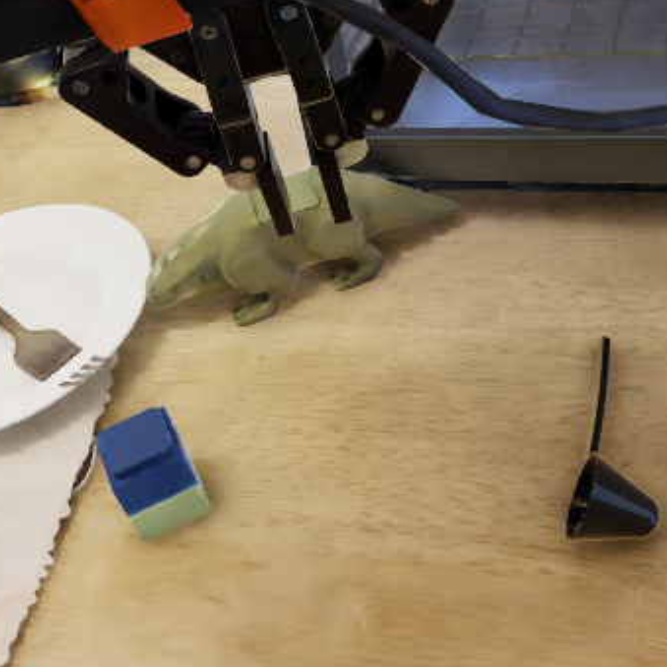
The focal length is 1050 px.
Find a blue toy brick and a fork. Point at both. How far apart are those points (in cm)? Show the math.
Blue toy brick: at (140, 449), depth ≈ 42.6 cm
Fork: at (32, 353), depth ≈ 52.2 cm
Offset in the image plane ≈ 8.1 cm
Depth offset = 52.2 - 42.6 = 9.6 cm
Straight-line distance = √(offset in the image plane² + depth offset²) = √(8.1² + 9.6²) = 12.6 cm
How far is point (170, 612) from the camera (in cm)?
41.9
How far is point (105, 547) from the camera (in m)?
0.449
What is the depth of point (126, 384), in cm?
51.9
